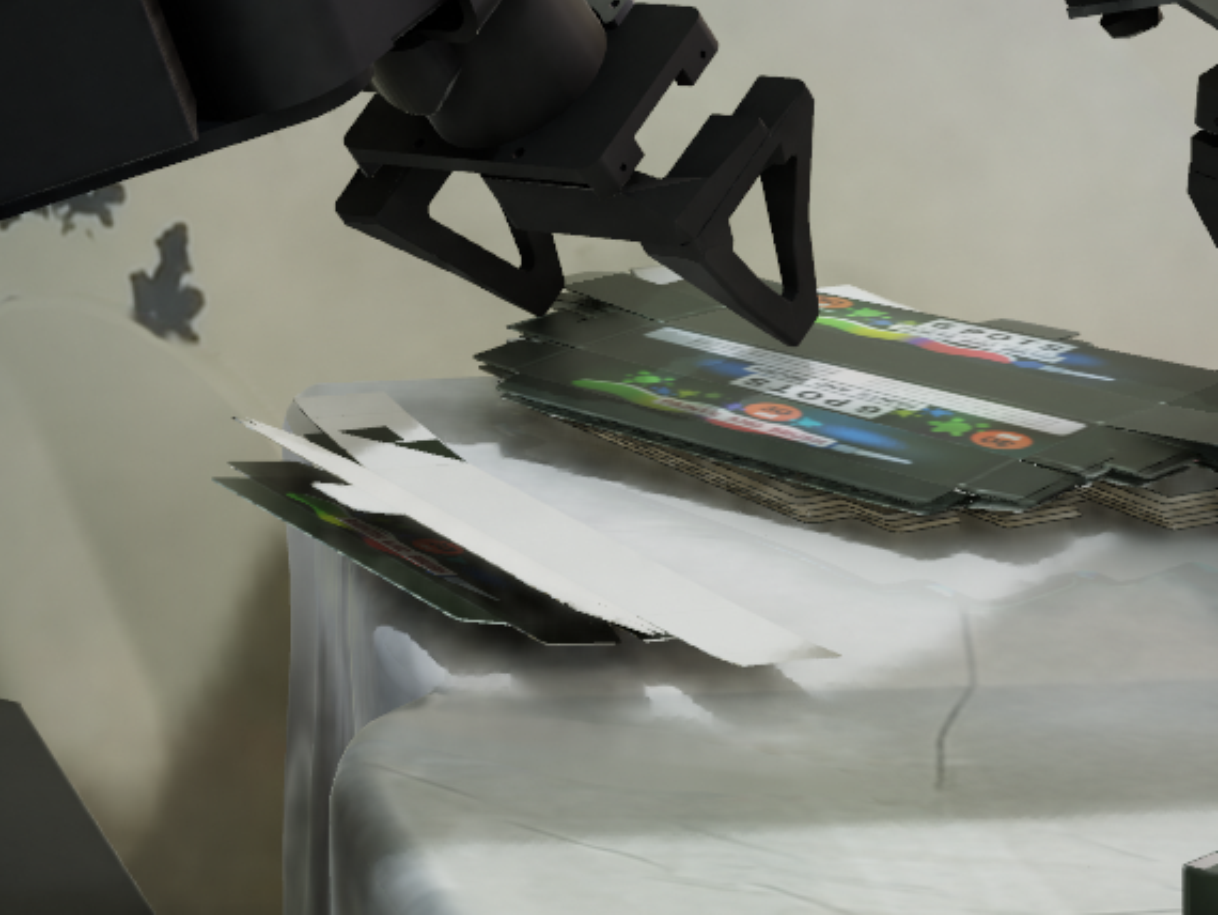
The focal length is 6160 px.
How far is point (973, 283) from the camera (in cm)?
202.0
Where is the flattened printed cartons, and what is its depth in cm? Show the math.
Position in the image: (917, 396)
Edges: (502, 345), (1151, 438)
Apparent size = sqrt((1151 - 502)^2 + (438 - 345)^2) = 656 px
Actual size ≈ 20.1 cm
Distance = focal length * actual size / apparent size = 6160 * 20.1 / 656 = 188.7 cm
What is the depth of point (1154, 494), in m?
1.753
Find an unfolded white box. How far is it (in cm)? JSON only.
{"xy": [498, 554], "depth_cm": 167.1}
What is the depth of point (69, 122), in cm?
169.0
